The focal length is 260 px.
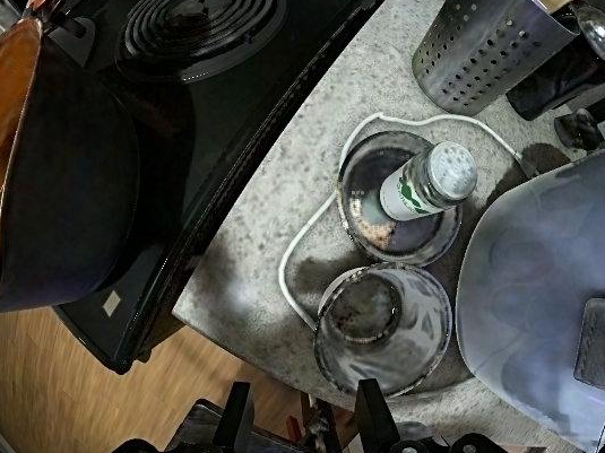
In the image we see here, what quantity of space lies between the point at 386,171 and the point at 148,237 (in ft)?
0.789

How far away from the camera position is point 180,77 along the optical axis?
222mm

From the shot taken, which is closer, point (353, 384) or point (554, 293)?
point (554, 293)

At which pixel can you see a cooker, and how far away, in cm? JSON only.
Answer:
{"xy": [527, 273], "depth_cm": 14.0}

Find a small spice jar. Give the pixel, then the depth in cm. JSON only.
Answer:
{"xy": [411, 179], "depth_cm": 17.4}

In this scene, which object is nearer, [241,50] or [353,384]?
[353,384]

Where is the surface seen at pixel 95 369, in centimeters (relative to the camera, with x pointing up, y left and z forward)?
(-87.3, 121.0, 106.5)

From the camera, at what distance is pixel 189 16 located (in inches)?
8.72

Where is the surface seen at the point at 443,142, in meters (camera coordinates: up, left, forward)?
(0.054, -0.094, 0.151)

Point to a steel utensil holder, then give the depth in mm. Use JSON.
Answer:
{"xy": [459, 54], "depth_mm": 185}

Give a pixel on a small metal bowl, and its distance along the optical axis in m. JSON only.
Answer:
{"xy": [357, 341], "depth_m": 0.244}

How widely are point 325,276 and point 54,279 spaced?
0.227 meters

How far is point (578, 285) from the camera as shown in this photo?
0.091m

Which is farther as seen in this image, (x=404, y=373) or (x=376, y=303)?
(x=376, y=303)

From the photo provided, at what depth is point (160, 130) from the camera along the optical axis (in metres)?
0.221

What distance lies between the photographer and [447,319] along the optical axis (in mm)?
171

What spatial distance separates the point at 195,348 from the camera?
1.108 meters

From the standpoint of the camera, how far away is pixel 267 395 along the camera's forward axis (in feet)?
3.620

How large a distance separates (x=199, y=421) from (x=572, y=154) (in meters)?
0.732

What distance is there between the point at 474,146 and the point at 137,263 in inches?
15.43

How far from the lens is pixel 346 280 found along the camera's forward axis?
17.0cm
